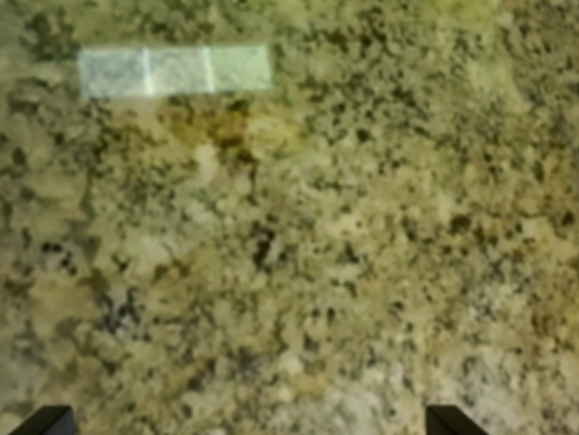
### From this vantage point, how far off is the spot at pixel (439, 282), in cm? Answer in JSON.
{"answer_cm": 31.1}

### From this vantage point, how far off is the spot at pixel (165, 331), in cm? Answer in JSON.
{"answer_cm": 26.2}

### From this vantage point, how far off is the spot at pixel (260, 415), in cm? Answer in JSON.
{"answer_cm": 26.6}

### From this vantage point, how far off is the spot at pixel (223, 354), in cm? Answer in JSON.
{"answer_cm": 26.8}

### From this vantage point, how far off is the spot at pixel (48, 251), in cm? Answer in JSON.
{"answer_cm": 25.5}

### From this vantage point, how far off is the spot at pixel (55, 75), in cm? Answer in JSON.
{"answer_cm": 27.5}

